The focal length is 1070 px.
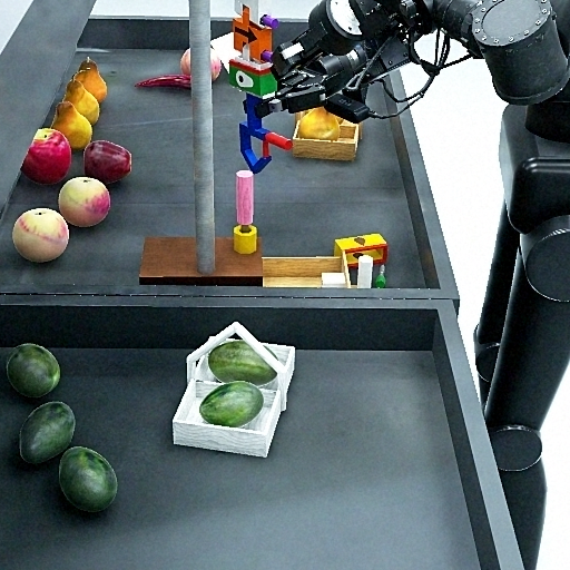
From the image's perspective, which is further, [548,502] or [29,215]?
[548,502]

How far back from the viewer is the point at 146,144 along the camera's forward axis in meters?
2.032

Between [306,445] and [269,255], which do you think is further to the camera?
[269,255]

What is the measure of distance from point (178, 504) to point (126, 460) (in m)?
0.101

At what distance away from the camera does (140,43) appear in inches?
96.48

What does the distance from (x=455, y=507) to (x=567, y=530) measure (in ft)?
3.865

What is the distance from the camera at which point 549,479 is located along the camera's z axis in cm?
243.7

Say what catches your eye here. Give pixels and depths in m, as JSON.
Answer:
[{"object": "pink yellow fruit", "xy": [33, 237], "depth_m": 1.617}, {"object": "dark red apple", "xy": [102, 168], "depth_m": 1.843}]

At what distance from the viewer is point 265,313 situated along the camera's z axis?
1.451m

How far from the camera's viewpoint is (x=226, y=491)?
1247 millimetres

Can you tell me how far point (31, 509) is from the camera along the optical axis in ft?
3.990

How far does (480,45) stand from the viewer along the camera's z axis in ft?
3.551

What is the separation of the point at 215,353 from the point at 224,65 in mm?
1054

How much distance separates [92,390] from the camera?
1401 millimetres

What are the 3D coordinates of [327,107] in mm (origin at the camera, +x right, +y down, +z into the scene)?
(70, -290, 1748)

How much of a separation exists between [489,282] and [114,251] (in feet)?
2.170

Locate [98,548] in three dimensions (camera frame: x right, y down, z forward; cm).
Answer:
(-20.3, 28.7, 116.8)

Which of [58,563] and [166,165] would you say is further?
[166,165]
